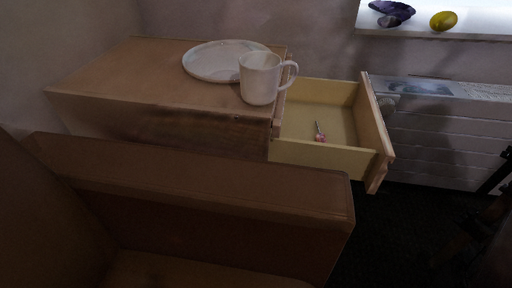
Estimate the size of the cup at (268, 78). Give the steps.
True span ≈ 12.6 cm
Opposite edges: (239, 78), (296, 78)
Span in the image = 296 - 239 = 57 px
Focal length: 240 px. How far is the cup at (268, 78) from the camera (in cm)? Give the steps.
Distance from the camera = focal length × true span / span in the image = 240 × 12.6 / 57 = 53.1 cm
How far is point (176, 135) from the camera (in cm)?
60.1
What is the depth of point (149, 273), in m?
0.562
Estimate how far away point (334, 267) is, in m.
0.959
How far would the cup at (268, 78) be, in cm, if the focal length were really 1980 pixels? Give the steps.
Distance from the camera = focal length × true span / span in the image = 1980 × 12.6 / 57 = 437.7 cm
